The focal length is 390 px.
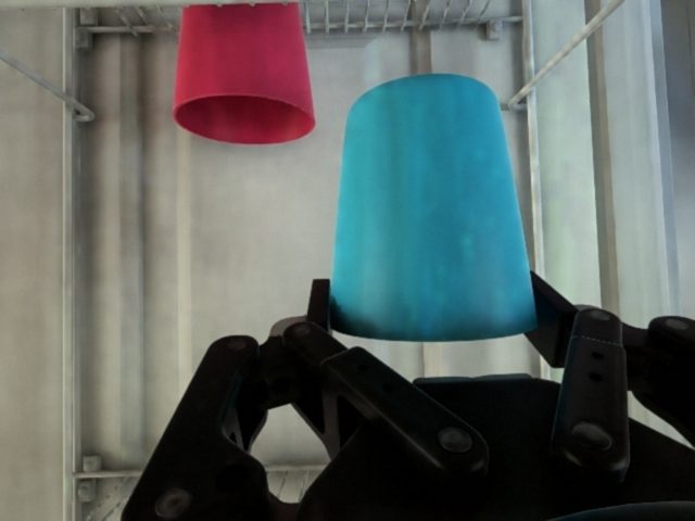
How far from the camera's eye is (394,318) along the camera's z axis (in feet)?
0.39

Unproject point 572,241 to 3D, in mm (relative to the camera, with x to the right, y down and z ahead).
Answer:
(157, -13, 273)

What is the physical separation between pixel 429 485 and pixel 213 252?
236mm

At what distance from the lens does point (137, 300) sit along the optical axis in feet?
0.90

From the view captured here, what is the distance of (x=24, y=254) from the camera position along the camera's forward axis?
0.27 meters

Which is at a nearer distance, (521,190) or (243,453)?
(243,453)

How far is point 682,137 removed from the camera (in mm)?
577

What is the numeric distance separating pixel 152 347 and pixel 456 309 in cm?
24.0

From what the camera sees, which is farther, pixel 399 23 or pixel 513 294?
pixel 399 23

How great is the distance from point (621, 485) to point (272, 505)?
0.207 feet

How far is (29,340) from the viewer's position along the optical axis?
26.8 centimetres

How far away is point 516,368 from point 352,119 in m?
0.21

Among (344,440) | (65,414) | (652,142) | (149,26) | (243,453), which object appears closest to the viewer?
(243,453)

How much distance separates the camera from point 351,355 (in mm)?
97

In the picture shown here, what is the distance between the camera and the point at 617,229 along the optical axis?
1.037ft

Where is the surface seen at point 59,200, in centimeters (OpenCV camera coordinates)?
(-20.1, -4.2, 27.3)

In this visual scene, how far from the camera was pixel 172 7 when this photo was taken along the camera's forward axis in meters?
0.29
